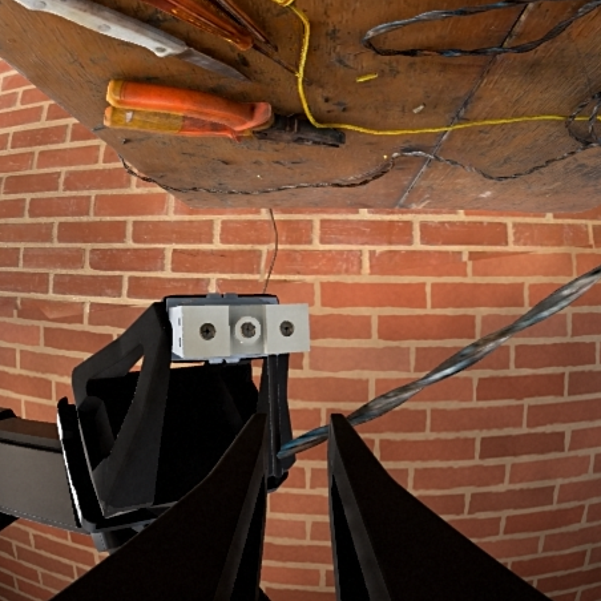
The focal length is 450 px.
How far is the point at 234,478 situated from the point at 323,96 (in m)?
0.321

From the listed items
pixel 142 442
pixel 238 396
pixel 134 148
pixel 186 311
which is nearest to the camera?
pixel 186 311

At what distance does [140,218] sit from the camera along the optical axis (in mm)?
930

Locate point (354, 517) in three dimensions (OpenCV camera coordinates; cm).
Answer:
(0.9, 3.5, 6.8)

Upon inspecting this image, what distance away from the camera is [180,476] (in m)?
0.176

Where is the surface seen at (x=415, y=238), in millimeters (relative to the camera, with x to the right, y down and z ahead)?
(227, -120, 869)

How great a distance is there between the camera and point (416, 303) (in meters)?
0.866

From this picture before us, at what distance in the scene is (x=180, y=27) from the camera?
0.231 m

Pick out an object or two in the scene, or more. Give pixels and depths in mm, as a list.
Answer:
- white handled knife (95, 21): 202 mm
- dark twisted cable (399, 398): 121 mm
- amber handled screwdriver (178, 1): 186 mm

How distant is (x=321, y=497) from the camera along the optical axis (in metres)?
0.876

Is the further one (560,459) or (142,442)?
(560,459)

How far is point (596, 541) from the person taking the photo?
80.5cm

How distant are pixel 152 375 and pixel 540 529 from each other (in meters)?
1.022

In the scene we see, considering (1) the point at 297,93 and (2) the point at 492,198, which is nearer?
(1) the point at 297,93

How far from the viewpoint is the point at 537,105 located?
31.8cm

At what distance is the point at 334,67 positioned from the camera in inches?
11.16

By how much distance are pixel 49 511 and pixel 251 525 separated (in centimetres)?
28.2

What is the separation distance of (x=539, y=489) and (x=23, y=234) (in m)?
1.326
